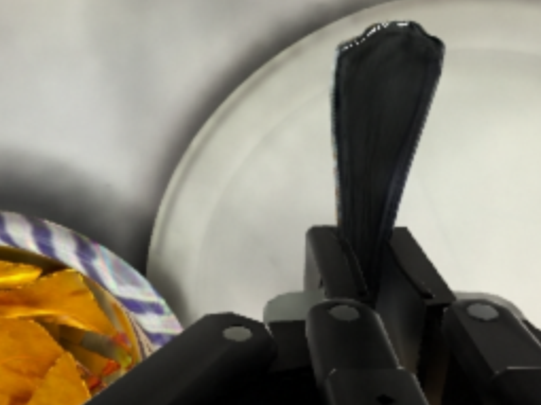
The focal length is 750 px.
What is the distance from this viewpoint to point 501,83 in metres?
0.270

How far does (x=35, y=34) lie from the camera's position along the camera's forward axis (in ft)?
0.827

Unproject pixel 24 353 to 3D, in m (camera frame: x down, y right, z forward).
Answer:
(0.056, -0.092, 0.272)

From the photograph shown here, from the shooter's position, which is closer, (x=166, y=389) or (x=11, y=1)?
(x=166, y=389)

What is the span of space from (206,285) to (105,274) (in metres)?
0.049

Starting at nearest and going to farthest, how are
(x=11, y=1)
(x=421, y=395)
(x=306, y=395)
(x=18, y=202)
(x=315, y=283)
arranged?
(x=421, y=395), (x=306, y=395), (x=315, y=283), (x=11, y=1), (x=18, y=202)

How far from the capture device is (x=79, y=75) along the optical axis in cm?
25.8

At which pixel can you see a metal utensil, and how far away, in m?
[372, 83], 0.140 m

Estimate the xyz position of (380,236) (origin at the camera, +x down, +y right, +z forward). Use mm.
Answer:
(7, 23, 158)

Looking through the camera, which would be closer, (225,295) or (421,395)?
(421,395)

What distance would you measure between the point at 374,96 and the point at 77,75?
14.7 centimetres

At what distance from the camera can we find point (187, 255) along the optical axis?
0.880 feet

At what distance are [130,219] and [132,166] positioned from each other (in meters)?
0.021

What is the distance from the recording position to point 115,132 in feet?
0.875

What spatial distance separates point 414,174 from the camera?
28.0 cm

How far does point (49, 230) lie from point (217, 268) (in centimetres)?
7.0

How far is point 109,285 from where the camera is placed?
24.8 centimetres

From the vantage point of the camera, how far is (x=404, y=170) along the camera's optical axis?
0.152 meters
